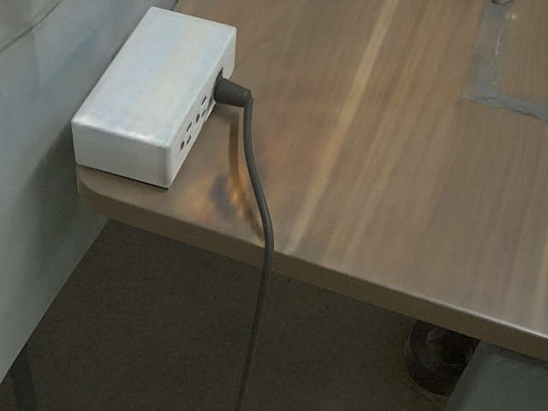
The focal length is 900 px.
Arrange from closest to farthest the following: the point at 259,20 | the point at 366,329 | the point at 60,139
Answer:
the point at 60,139 < the point at 259,20 < the point at 366,329

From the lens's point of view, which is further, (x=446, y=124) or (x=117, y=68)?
(x=446, y=124)

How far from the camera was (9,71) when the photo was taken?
58.9 centimetres

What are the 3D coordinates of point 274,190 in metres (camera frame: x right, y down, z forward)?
(0.000, -0.011, 0.647)

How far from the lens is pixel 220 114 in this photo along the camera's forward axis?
2.269ft

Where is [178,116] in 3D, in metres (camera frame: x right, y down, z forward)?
(-0.066, -0.061, 0.617)

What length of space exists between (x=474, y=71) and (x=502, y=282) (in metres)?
0.220

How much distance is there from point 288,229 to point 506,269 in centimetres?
15.4

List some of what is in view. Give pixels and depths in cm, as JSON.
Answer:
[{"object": "white power outlet box", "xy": [121, 140], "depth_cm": 60.7}]

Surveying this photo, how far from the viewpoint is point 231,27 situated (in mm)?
686

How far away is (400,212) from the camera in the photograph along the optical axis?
0.647 m

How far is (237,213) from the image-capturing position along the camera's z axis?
2.064 feet

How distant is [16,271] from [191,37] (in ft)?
0.749

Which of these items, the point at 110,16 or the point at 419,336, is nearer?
the point at 110,16

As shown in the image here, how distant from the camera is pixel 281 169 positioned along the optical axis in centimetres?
66.2

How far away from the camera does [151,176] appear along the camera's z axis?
625mm

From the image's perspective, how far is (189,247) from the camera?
5.580 ft

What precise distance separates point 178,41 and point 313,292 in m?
1.045
